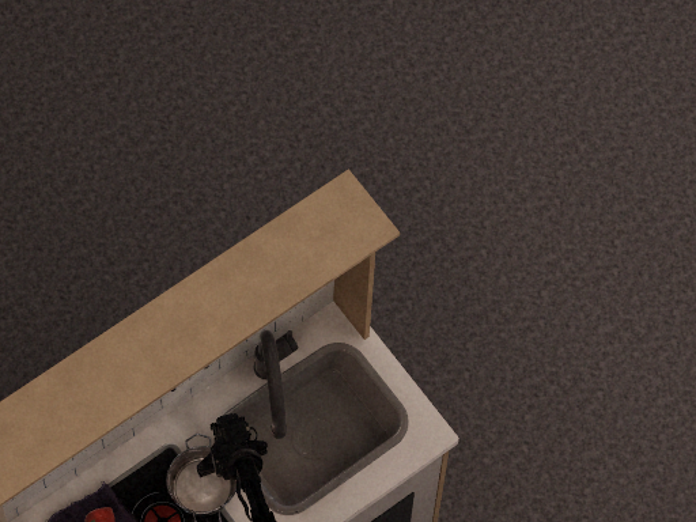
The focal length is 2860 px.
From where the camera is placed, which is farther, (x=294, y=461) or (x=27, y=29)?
(x=27, y=29)

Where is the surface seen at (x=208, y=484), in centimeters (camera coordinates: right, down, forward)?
(-19.6, 31.5, 402.4)

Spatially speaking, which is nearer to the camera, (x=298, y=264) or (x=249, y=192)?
(x=298, y=264)

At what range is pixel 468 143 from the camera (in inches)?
195.26

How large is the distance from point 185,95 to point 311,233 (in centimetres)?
130.6

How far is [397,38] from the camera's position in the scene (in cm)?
503.5

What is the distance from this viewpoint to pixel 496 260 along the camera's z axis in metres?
4.876

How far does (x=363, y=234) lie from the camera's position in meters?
3.724

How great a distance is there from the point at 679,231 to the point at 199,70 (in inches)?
34.75

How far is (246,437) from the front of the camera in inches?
150.14

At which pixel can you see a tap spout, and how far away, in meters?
(272, 367), 3.908 meters

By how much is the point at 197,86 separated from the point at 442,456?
43.86 inches

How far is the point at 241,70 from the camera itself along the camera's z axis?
5005 mm

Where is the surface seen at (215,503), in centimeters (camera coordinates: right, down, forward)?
(-18.6, 34.1, 401.2)

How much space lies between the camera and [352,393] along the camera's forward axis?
4.166m

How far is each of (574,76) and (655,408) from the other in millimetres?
628

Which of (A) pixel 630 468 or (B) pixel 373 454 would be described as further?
(A) pixel 630 468

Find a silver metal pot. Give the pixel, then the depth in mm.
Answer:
(181, 479), 4028 mm

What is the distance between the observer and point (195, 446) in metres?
4.063
